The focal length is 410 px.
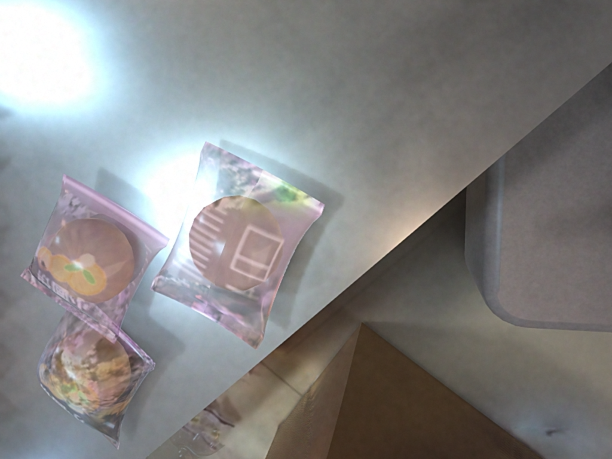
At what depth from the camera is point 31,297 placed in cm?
29.3

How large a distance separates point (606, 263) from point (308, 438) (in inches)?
19.29

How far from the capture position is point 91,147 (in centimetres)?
25.9

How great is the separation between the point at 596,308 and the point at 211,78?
0.550m

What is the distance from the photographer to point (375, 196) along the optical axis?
0.729ft

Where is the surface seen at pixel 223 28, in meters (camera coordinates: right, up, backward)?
(-0.045, 0.110, -0.225)

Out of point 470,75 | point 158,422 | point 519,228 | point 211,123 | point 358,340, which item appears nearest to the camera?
point 470,75

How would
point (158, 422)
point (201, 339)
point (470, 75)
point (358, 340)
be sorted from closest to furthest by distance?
point (470, 75) < point (201, 339) < point (158, 422) < point (358, 340)

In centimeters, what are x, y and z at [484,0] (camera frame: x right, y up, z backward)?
(8.4, 10.7, -19.4)

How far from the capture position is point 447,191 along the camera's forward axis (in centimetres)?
21.3

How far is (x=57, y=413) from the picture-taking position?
1.008ft

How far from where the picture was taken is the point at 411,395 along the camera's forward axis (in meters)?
0.739

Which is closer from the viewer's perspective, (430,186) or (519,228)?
(430,186)

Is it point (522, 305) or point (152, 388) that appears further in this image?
point (522, 305)

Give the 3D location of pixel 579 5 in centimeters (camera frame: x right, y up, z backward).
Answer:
(12.3, 10.0, -18.5)

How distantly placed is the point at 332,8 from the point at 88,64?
0.492ft

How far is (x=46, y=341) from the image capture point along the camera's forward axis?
0.974 ft

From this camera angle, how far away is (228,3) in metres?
0.222

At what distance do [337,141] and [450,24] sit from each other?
0.077m

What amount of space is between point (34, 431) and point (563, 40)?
0.425 m

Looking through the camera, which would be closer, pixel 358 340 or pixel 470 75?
pixel 470 75

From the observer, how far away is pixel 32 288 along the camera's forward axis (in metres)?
0.291

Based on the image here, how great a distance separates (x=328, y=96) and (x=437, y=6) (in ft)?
0.218
